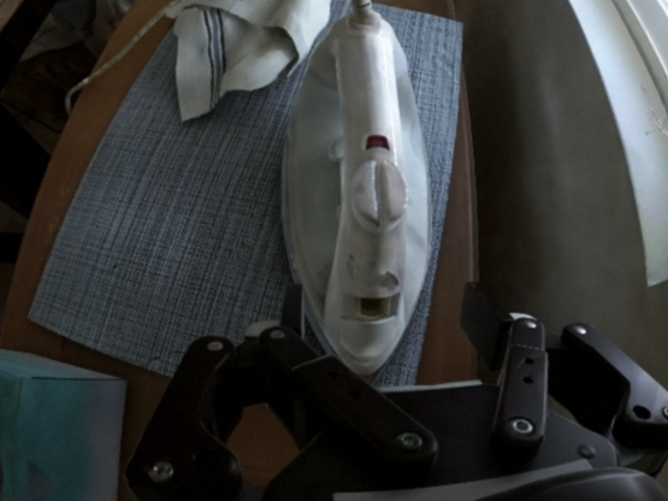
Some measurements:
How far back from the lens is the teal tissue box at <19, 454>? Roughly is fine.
5 in or so.
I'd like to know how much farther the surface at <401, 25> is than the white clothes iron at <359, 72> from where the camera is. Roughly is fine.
Roughly 8 in farther from the camera.
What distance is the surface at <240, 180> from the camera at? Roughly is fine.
13 in, roughly.
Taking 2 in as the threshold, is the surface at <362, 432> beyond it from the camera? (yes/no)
Yes
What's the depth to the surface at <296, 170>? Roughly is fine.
11 in, roughly.
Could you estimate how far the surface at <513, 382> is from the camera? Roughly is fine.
That's 3 in.
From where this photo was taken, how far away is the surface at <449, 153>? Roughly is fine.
Approximately 13 in.
